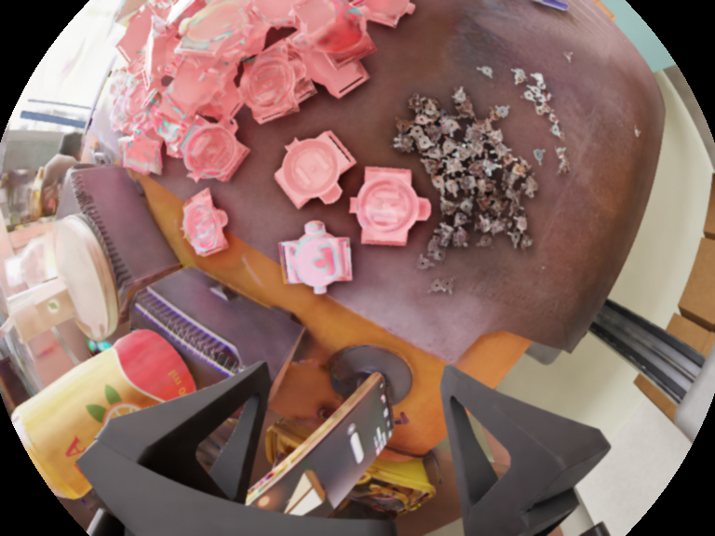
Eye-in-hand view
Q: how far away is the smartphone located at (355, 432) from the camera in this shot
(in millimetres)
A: 149 millimetres
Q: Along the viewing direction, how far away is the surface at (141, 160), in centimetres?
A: 18.1 centimetres
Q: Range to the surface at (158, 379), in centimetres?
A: 12.8 centimetres
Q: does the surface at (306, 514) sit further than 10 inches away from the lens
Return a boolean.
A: false
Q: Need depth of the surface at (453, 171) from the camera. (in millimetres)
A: 180 millimetres
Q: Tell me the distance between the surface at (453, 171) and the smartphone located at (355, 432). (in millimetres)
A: 199 millimetres
